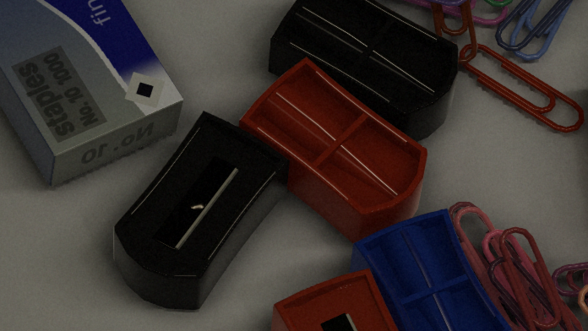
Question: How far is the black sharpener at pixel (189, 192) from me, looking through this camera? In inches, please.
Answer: 23.4 inches.

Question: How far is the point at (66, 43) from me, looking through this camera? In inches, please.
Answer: 23.9 inches.

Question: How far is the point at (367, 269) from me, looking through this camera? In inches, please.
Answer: 23.1 inches.

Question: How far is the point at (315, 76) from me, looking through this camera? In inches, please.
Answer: 24.0 inches.

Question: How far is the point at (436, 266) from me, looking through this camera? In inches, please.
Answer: 23.2 inches.

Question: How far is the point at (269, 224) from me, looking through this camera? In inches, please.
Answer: 23.8 inches.

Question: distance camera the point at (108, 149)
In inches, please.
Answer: 23.8 inches.

